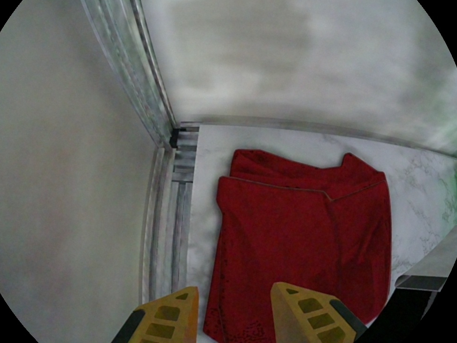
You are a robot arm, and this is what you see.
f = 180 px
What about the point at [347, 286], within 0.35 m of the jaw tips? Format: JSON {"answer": true}
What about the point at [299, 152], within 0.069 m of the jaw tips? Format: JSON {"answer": false}
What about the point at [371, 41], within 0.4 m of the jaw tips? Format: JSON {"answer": true}
